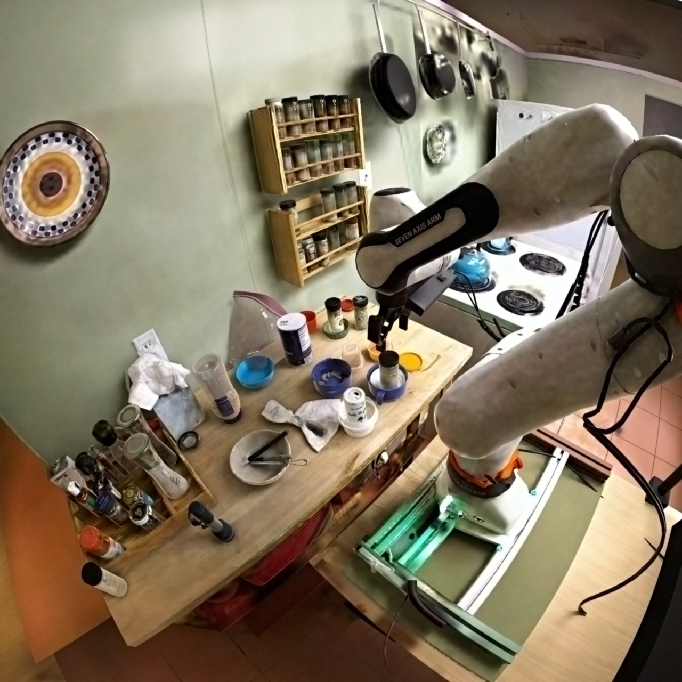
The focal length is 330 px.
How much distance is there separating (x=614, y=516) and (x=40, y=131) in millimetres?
1487

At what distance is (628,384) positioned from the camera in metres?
0.22

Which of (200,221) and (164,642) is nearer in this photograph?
(200,221)

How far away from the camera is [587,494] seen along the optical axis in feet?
1.91

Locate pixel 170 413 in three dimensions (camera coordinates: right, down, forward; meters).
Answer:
(-0.430, 0.184, 0.753)

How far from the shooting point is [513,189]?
28.4cm

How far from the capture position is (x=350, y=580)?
54.4cm

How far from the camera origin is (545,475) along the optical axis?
24.11 inches

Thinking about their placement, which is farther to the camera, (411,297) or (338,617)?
(338,617)

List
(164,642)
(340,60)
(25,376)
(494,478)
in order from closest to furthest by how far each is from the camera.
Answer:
(494,478), (25,376), (340,60), (164,642)

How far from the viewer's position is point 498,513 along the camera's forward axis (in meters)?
0.51

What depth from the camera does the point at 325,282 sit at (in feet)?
3.92

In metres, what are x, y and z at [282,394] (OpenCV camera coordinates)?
(-0.163, 0.147, 0.904)

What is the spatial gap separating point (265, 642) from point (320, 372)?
1218 millimetres

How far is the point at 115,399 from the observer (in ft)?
2.48

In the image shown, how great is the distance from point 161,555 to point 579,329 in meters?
0.83

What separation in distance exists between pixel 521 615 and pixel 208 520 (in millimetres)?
632
